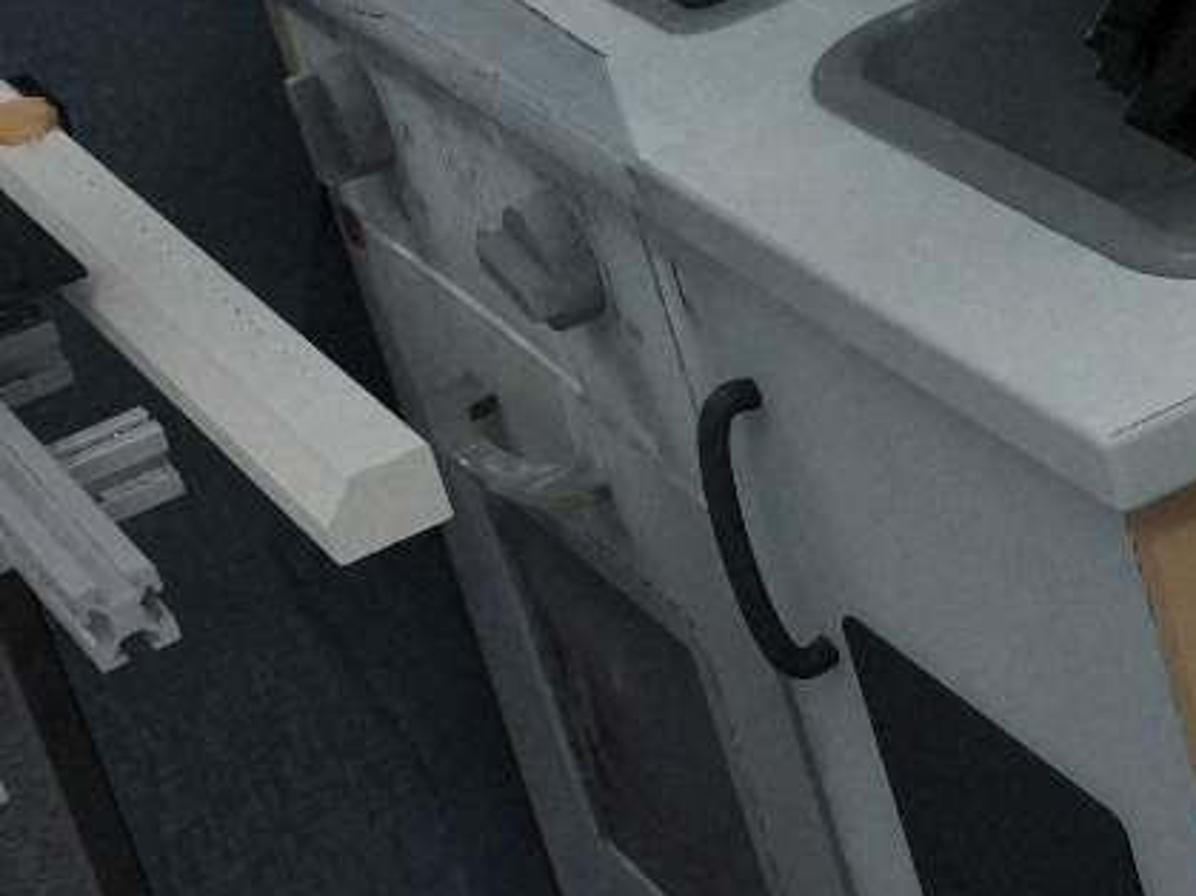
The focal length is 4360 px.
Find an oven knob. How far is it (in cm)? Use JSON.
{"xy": [326, 112], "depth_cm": 142.2}
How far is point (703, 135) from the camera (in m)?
1.155
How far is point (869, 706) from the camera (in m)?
1.190
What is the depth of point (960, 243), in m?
1.045
